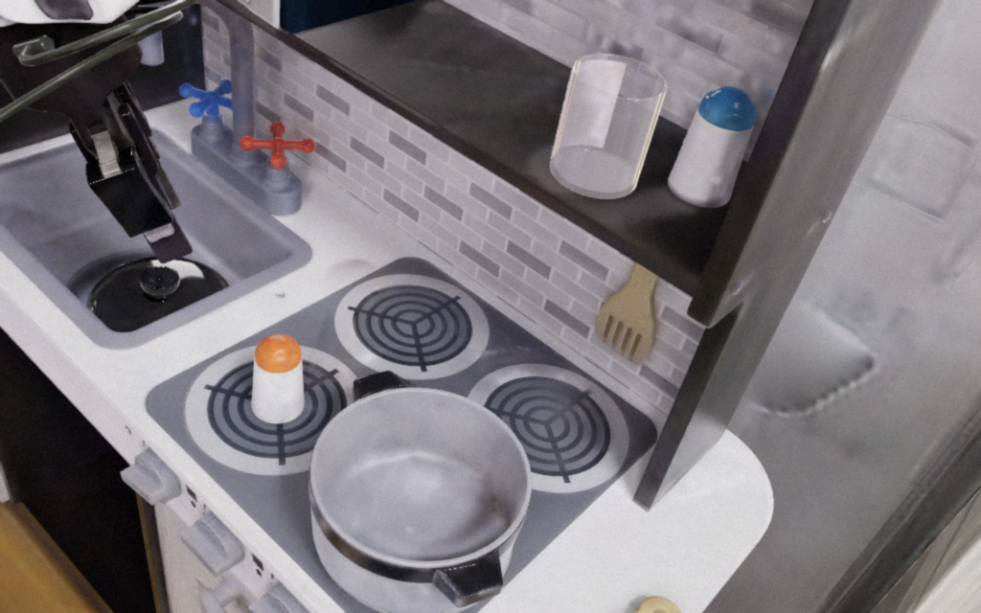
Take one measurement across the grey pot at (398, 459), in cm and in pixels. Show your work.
True size ≈ 13.3 cm
Opposite edges: (378, 608), (449, 391)
Apparent size = √((449 - 378)² + (608 - 391)²) = 228 px
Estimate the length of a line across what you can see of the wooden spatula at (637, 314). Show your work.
True size ≈ 3.8 cm
Opposite edges: (611, 296), (657, 327)
Apparent size = √((657 - 611)² + (327 - 296)²) = 55 px
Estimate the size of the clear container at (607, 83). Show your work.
True size ≈ 7.5 cm
Opposite edges: (585, 196), (625, 56)
Apparent size = √((625 - 585)² + (196 - 56)²) = 146 px
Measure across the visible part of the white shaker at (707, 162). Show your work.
True size ≈ 4.4 cm
Opposite edges: (693, 204), (719, 127)
Apparent size = √((719 - 693)² + (204 - 127)²) = 81 px
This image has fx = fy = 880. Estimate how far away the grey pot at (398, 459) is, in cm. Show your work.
Distance = focal length × true size / apparent size = 880 × 13.3 / 228 = 51.3 cm
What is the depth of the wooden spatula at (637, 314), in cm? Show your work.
Distance = focal length × true size / apparent size = 880 × 3.8 / 55 = 60.8 cm
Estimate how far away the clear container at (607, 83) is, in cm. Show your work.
Distance = focal length × true size / apparent size = 880 × 7.5 / 146 = 45.2 cm
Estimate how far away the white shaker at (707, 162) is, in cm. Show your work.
Distance = focal length × true size / apparent size = 880 × 4.4 / 81 = 47.8 cm
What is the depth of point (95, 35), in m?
0.380
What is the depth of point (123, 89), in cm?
52.5
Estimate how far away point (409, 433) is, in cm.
56.1
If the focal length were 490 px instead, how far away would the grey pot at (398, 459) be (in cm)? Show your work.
Distance = focal length × true size / apparent size = 490 × 13.3 / 228 = 28.6 cm
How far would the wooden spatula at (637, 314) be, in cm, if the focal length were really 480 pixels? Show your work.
Distance = focal length × true size / apparent size = 480 × 3.8 / 55 = 33.2 cm
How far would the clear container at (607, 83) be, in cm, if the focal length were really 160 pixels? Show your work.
Distance = focal length × true size / apparent size = 160 × 7.5 / 146 = 8.2 cm
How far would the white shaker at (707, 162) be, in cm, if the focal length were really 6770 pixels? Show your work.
Distance = focal length × true size / apparent size = 6770 × 4.4 / 81 = 367.8 cm
